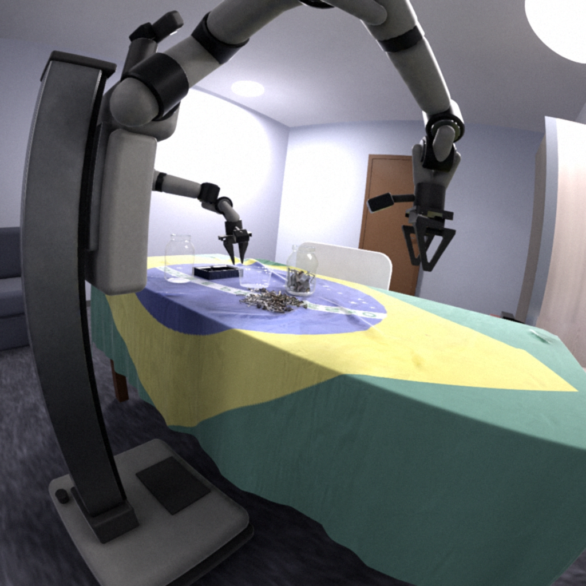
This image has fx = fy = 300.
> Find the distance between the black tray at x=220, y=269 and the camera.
About 121.1 centimeters.
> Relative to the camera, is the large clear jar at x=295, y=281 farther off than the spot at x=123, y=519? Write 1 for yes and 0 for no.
1
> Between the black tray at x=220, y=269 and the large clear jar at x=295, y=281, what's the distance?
About 40.0 centimeters.
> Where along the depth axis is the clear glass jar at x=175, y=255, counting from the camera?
About 92.7 centimeters.
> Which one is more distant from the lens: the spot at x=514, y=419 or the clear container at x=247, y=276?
The clear container at x=247, y=276.
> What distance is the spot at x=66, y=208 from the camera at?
About 37.2 centimeters.
